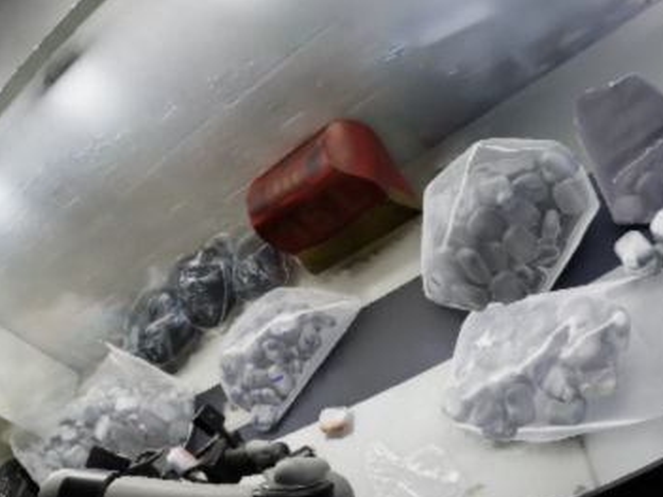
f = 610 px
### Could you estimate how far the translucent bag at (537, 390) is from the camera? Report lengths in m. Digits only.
0.76

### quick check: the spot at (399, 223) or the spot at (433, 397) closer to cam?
spot at (433, 397)

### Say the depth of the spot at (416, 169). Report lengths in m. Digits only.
1.31

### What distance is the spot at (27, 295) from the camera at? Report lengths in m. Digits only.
1.58

